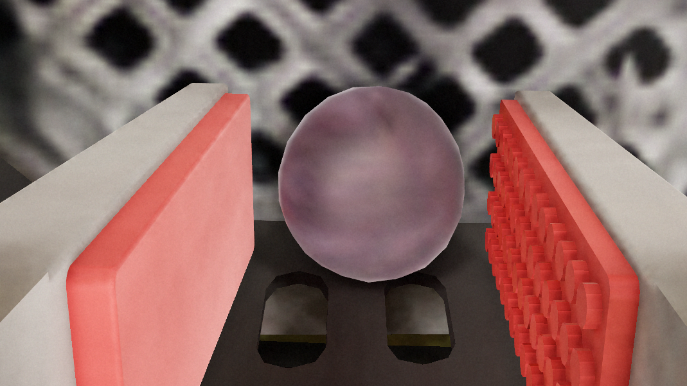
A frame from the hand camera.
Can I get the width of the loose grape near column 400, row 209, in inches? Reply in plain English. Around 1.0 inches, I'd say.
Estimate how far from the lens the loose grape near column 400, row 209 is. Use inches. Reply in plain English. I'd say 4.1 inches.
